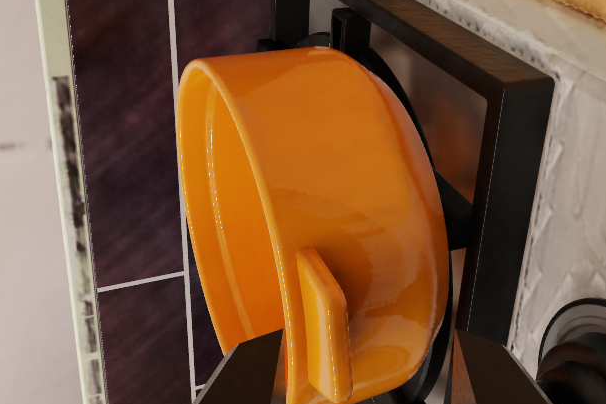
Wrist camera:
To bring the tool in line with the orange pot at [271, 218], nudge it left.
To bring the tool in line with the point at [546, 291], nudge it right.
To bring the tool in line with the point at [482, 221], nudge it right.
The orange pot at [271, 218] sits 16.0 centimetres from the camera.
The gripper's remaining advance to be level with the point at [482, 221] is 4.8 centimetres.
